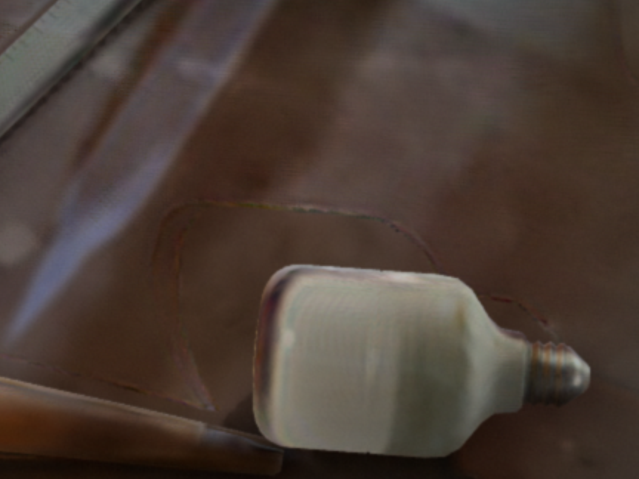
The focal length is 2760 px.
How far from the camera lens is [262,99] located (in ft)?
4.025

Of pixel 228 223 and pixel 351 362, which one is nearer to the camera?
pixel 351 362

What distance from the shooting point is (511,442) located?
3.744ft

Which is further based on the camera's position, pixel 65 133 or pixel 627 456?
pixel 65 133

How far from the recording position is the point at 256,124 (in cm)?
122.0

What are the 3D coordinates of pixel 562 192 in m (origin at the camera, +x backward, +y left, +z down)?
(-1.201, -0.106, -0.020)

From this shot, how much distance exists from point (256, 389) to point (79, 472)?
9.3cm

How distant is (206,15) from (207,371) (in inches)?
7.13

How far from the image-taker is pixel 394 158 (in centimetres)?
121.1

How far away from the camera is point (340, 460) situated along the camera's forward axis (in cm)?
113.8

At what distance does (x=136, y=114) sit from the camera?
4.015 feet

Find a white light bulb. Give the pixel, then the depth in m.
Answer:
(364,330), 1.084 m

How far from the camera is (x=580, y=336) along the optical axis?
1.165 m

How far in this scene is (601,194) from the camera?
1.200 meters

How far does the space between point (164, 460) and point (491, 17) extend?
268 millimetres

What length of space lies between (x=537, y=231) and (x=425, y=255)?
5.0 centimetres

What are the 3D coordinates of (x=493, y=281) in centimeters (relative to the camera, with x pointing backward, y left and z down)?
(-117.9, -7.4, 1.8)

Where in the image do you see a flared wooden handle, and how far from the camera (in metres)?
[64, 429], 1.114 metres
